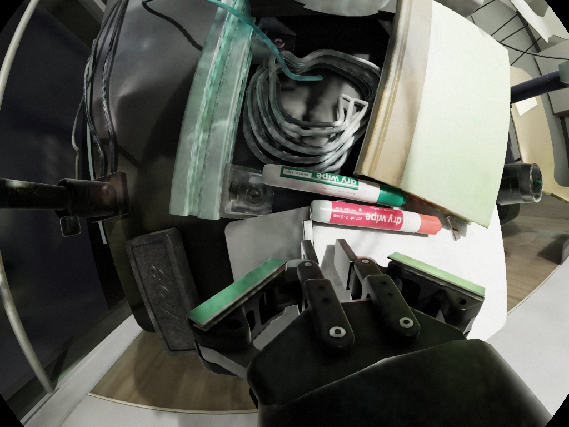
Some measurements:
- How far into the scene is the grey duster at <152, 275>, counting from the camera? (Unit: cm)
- Maybe 18.2 cm.
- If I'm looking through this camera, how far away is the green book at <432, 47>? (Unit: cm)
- Roughly 14.2 cm.
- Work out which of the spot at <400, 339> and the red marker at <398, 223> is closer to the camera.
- It looks like the spot at <400, 339> is nearer.
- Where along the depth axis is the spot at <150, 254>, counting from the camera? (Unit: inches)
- Around 7.1 in.
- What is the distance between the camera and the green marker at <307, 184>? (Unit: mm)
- 174 mm.
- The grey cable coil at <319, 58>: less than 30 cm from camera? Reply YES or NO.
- YES.
